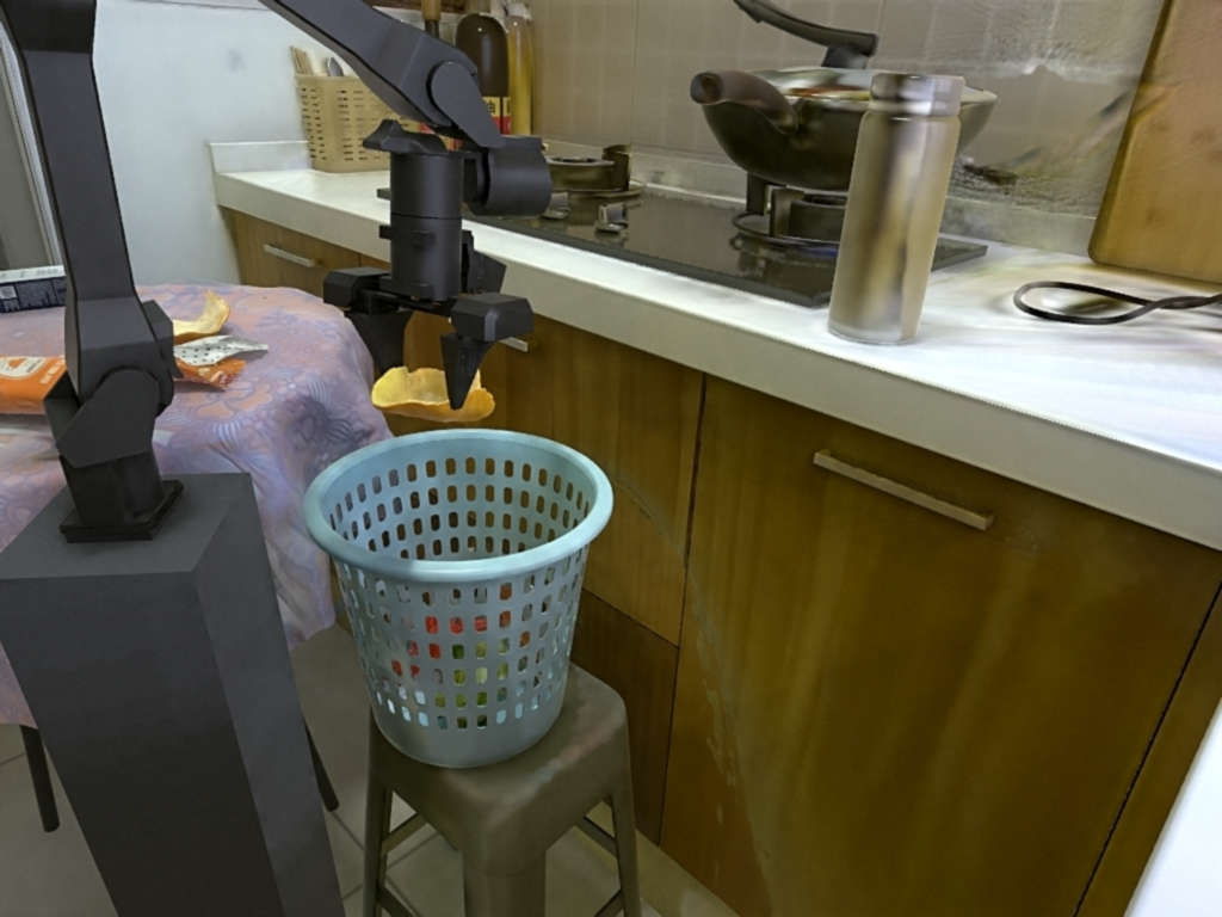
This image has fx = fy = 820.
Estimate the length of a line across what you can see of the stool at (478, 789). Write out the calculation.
Physical size ~ 29.5 cm
Edges: (366, 789), (632, 789)
Apparent size = 632 - 366 = 266 px
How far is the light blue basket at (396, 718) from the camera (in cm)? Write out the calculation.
Physical size ~ 33.8 cm
Edges: (429, 431), (542, 736)
Apparent size = sqrt((542 - 429)**2 + (736 - 431)**2) = 325 px
Distance from the camera = focal length * physical size / apparent size = 820 * 33.8 / 325 = 85.3 cm
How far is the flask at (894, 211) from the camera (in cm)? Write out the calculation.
Physical size ~ 19.6 cm
Edges: (873, 342), (918, 74)
Apparent size = sqrt((918 - 873)**2 + (342 - 74)**2) = 272 px
Distance from the camera = focal length * physical size / apparent size = 820 * 19.6 / 272 = 59.1 cm
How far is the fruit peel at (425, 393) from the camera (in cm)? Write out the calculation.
Physical size ~ 10.4 cm
Edges: (371, 391), (492, 397)
Apparent size = sqrt((492 - 371)**2 + (397 - 391)**2) = 121 px
Distance from the camera = focal length * physical size / apparent size = 820 * 10.4 / 121 = 70.5 cm
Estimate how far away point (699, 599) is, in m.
0.865
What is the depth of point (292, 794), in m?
0.780
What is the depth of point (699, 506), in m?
0.826
